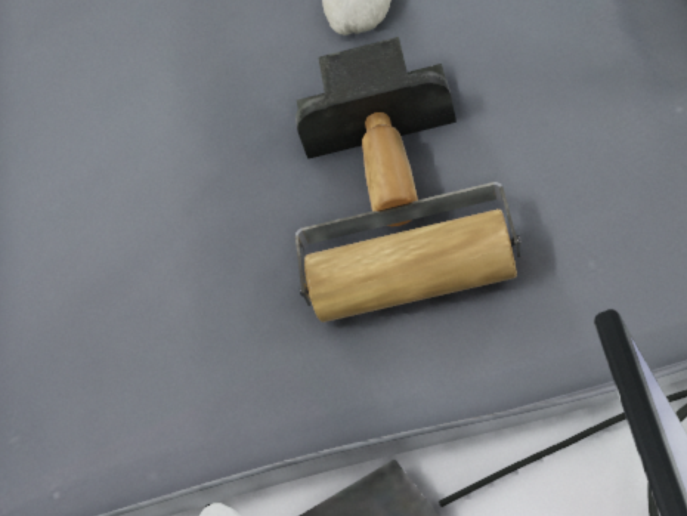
Give the depth of the thin cable at <560, 447> relative to the camera. Measure in centimeters. Digits only.

54.0

Give me the depth of pixel <189, 340>. Measure in centimeters. Digits only.

63.0

Estimate the distance between the camera and pixel <155, 126>. Measure in centimeters. Digits only.

73.6

